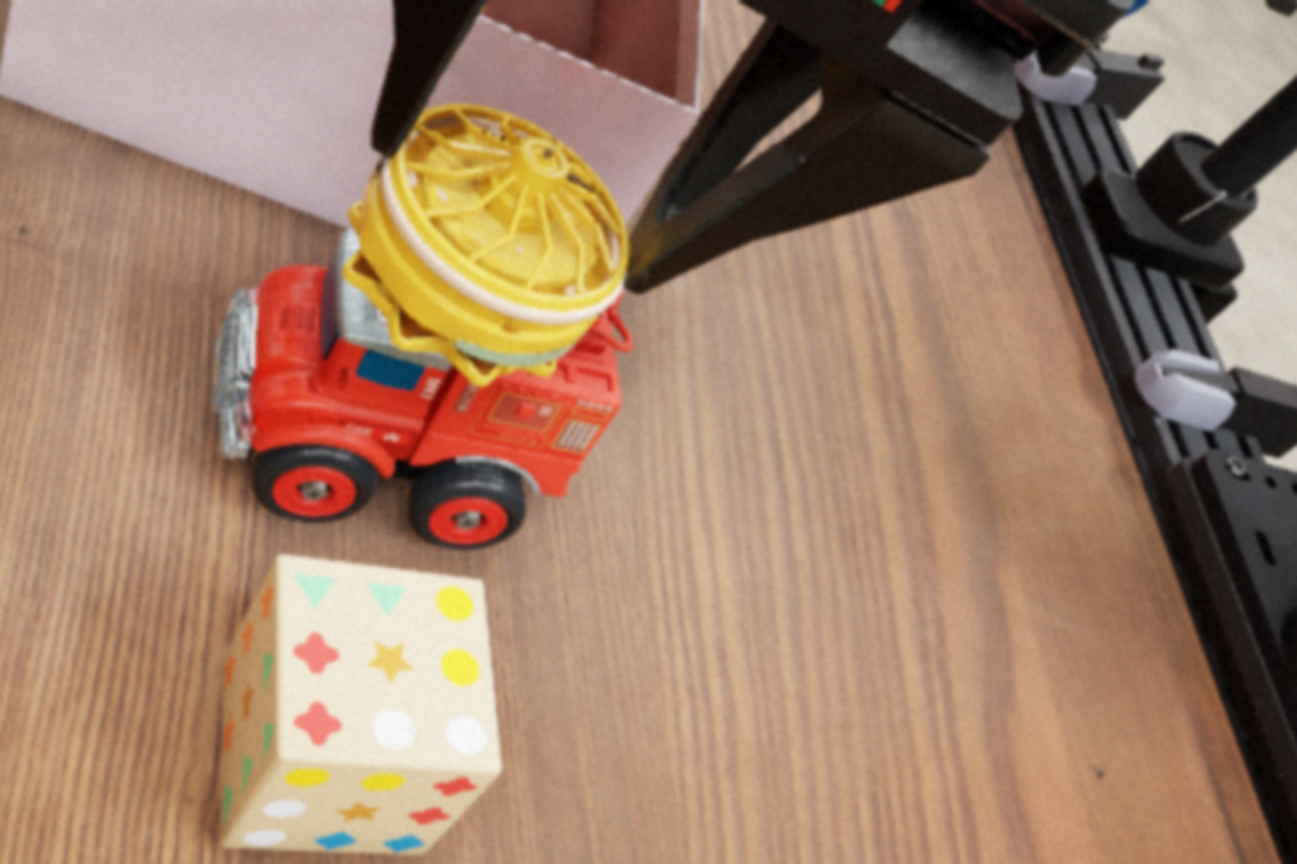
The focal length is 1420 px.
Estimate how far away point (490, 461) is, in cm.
37.7
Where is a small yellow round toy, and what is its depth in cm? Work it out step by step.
Position in the image: (465, 245)
Opposite edges: (396, 345), (568, 148)
Size in pixels = √((568 - 396)² + (345 - 148)²) = 262 px
True size ≈ 4.7 cm
Depth = focal length × true size / size in pixels = 1420 × 4.7 / 262 = 25.5 cm
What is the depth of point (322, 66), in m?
0.406
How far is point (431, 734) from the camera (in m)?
0.306
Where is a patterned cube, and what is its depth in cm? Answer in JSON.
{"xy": [335, 737], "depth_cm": 29.6}
